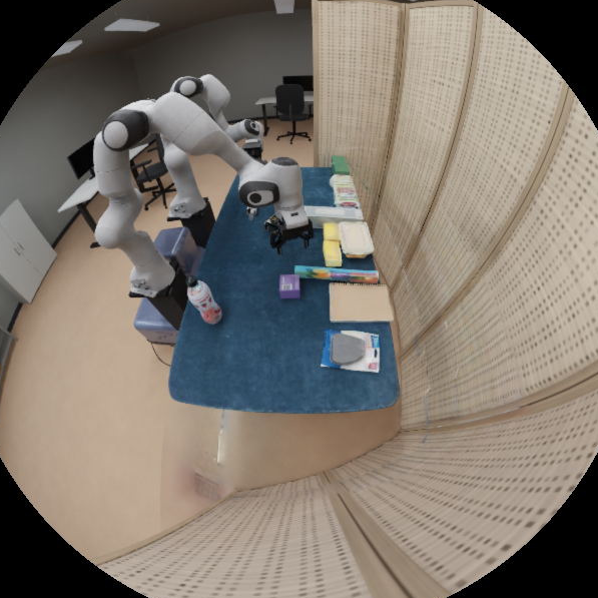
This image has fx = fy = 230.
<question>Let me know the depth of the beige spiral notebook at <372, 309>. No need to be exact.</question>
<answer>~75 centimeters</answer>
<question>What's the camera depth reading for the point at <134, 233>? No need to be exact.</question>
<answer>~60 centimeters</answer>
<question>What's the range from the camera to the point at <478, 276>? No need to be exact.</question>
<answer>~68 centimeters</answer>
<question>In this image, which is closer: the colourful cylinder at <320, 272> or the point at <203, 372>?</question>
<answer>the point at <203, 372></answer>
